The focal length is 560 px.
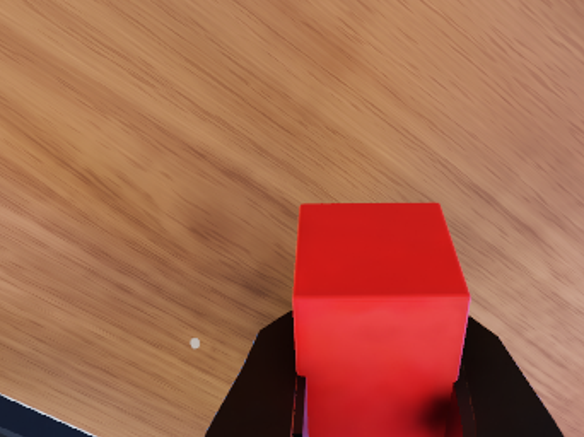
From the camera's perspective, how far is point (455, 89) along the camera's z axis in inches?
5.84

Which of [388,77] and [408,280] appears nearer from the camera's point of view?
[408,280]

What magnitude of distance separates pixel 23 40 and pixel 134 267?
0.08 meters

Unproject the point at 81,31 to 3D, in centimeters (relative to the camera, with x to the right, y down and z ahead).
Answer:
(-5.5, -4.9, 14.8)

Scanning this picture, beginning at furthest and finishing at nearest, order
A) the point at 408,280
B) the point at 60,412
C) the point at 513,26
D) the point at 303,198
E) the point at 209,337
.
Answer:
the point at 60,412
the point at 209,337
the point at 303,198
the point at 513,26
the point at 408,280

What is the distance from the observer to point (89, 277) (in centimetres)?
19.5

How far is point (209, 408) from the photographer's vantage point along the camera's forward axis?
22.9cm

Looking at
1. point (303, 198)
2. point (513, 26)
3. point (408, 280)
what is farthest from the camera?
point (303, 198)

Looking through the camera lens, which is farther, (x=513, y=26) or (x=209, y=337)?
(x=209, y=337)

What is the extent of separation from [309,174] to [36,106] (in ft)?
0.26

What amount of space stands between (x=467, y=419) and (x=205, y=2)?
0.369ft

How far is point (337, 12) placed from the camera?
0.14 metres

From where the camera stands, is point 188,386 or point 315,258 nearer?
point 315,258

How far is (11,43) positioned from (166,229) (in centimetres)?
6.7

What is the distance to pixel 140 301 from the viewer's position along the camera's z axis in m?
0.20

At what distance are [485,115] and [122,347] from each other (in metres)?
0.15

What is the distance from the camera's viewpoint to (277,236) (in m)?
0.18

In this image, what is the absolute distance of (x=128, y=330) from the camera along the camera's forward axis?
20.7 centimetres

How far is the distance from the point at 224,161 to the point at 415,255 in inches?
3.26

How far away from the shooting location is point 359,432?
108 mm

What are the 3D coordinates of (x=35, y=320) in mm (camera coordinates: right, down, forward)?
(-91, 36, 207)

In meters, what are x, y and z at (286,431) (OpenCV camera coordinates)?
(-0.001, 0.033, 0.088)

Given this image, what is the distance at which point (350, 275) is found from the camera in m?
0.09
